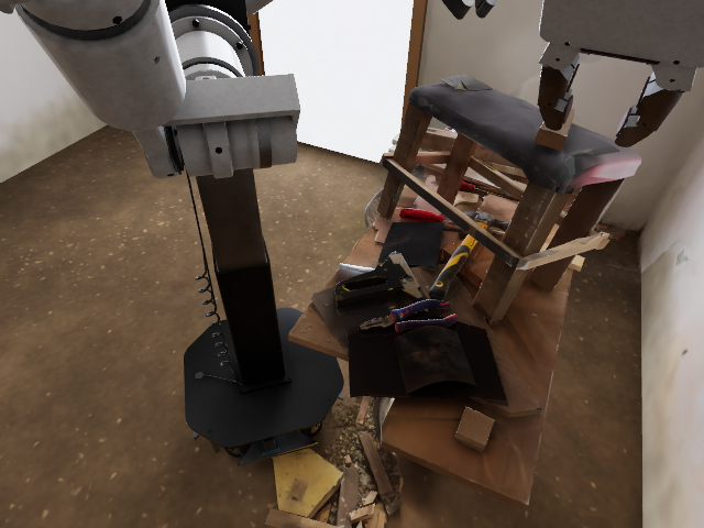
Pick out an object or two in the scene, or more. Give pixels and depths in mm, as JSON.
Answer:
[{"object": "small wood block", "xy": [466, 435], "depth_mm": 623}, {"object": "flat brown scrap", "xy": [345, 498], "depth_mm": 1424}, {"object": "yellow foam slab", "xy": [301, 484], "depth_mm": 1423}, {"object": "flat black sheet", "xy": [370, 354], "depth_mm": 717}, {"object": "wooden stool", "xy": [584, 151], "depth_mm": 652}]

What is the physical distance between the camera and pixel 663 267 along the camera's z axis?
200.9 cm

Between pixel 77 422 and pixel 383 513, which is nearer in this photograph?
pixel 383 513

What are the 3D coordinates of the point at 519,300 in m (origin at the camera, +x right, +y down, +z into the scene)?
(0.324, 0.071, 0.840)

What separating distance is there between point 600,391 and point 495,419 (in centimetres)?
138.9

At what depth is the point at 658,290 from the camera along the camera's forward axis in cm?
197.7

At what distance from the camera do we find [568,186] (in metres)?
0.632

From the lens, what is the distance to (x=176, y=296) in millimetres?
2113

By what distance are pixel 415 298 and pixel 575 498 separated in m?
1.171

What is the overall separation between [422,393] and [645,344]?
172.4cm

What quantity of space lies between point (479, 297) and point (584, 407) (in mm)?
1267

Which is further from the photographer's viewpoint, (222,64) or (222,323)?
(222,323)

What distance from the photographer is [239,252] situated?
1.094 metres

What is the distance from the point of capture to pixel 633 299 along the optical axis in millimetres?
2166

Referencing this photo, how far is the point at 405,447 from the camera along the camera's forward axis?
63.1 centimetres

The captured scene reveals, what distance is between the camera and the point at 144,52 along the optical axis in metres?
0.311

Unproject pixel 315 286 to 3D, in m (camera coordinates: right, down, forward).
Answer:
(-0.185, 0.113, 2.186)

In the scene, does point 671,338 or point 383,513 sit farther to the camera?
point 671,338
